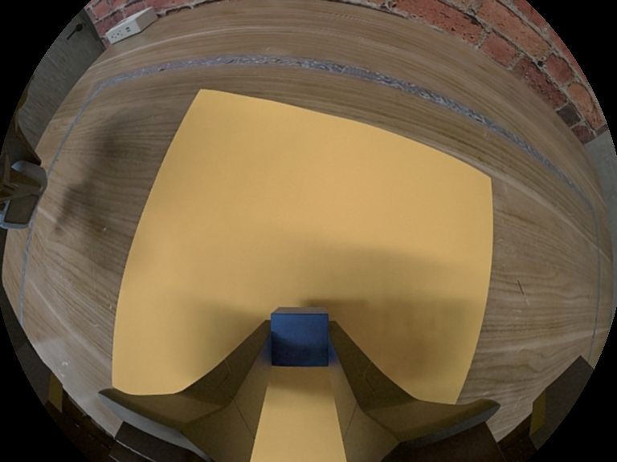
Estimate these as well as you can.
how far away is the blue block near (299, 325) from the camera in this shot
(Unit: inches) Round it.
approximately 3 inches
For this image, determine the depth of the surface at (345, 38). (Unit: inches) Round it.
approximately 8 inches
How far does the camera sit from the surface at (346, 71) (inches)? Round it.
approximately 7 inches
